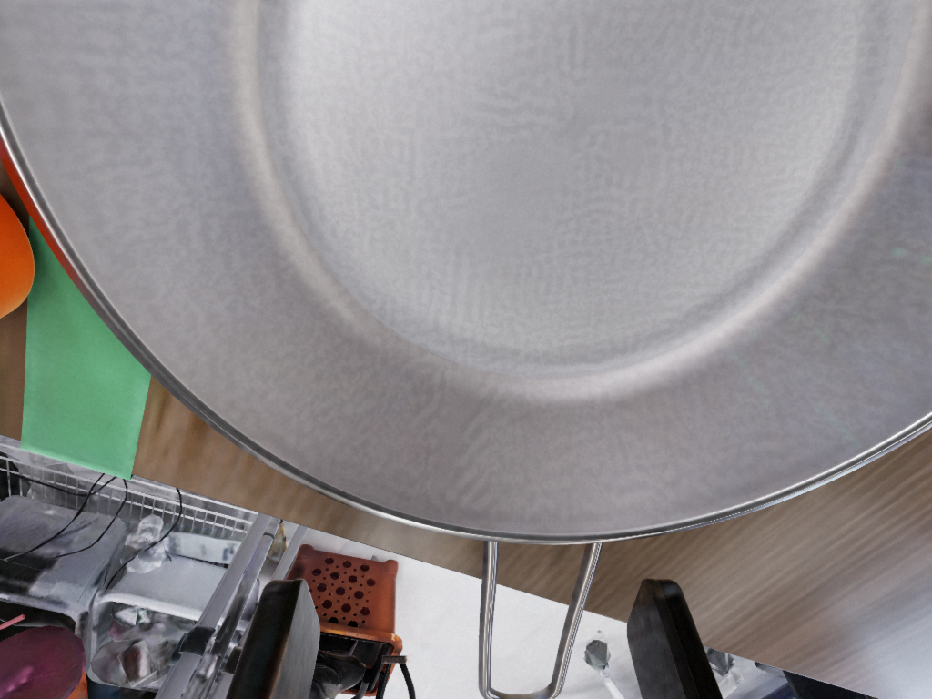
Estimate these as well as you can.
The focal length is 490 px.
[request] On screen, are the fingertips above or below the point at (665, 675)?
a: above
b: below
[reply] a
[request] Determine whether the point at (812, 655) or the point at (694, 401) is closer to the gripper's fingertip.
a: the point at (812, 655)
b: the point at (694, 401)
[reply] b
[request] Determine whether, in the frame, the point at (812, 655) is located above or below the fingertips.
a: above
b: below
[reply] b
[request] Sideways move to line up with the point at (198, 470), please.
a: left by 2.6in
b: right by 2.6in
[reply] a
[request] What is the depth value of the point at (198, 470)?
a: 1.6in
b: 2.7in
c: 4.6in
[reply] c
